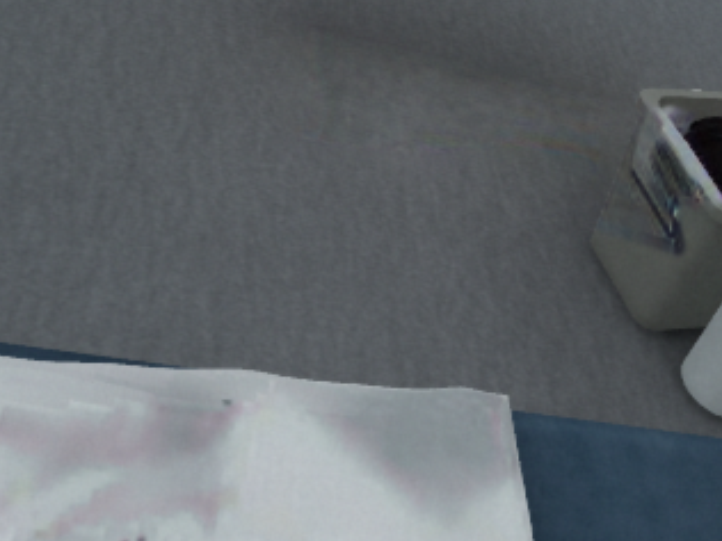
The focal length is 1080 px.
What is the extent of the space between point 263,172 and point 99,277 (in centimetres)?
33.7

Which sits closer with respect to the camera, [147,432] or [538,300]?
[147,432]

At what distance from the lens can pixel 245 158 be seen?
1.652 m

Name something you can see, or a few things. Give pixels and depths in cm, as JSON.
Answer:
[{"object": "crate", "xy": [700, 167], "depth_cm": 146.9}]

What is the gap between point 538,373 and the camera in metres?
1.500

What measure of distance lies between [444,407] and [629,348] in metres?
1.260

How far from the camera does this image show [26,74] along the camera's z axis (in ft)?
5.417

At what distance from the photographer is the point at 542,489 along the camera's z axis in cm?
40.4

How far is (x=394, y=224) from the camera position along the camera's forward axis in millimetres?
1638

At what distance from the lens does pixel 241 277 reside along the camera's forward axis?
4.849 ft

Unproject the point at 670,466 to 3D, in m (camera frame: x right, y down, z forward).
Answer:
(0.127, 0.081, 0.429)

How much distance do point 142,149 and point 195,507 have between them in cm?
133.9

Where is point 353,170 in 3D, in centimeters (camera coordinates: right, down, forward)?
(-1.1, -15.4, 170.2)

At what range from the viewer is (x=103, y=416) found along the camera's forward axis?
13.23 inches

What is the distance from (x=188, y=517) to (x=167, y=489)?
1.1 centimetres

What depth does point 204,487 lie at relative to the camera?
321 mm
